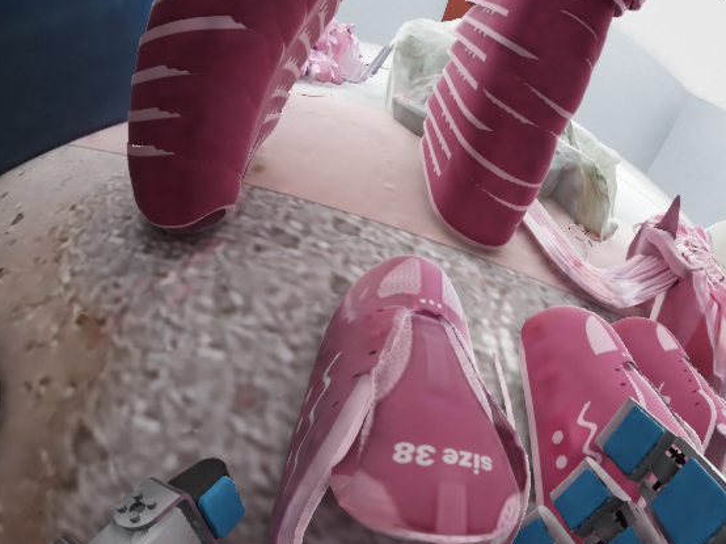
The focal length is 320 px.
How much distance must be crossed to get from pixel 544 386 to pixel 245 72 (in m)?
0.308

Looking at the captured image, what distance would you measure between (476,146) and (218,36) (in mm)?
268

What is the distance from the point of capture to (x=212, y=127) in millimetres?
173

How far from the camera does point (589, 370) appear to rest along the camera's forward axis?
191mm

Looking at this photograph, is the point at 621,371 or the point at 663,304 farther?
the point at 663,304

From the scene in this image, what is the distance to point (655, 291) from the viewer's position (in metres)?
0.312

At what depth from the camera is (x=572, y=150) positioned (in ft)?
1.654

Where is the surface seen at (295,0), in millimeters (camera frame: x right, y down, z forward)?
(-38, -157, 136)

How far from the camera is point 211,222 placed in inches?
10.87

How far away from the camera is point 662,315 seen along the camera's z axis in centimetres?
33.4

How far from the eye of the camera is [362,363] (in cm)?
13.4

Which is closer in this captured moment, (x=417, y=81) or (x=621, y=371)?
(x=621, y=371)

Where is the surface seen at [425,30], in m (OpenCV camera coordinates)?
(0.161, -0.627, 0.657)

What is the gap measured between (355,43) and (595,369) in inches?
52.28

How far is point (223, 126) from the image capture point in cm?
17.7

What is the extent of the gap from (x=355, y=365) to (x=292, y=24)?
197mm

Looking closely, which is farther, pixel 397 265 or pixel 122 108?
pixel 122 108
